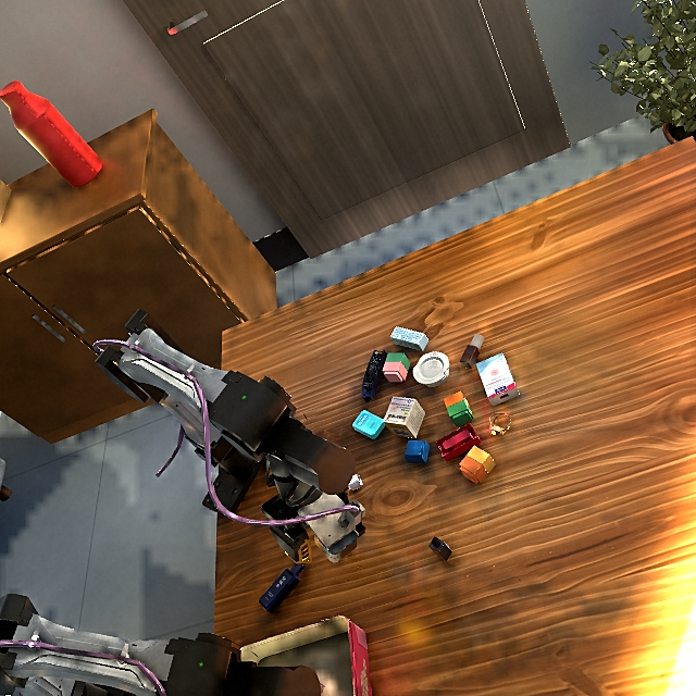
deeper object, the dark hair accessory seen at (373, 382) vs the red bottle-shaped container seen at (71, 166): the red bottle-shaped container
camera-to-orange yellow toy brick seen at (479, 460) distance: 1.17m
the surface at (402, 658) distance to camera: 1.08m
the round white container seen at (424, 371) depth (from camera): 1.34m
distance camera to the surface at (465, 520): 1.16m
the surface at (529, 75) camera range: 2.42m
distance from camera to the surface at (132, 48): 2.27m
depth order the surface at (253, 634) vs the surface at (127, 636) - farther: the surface at (127, 636)
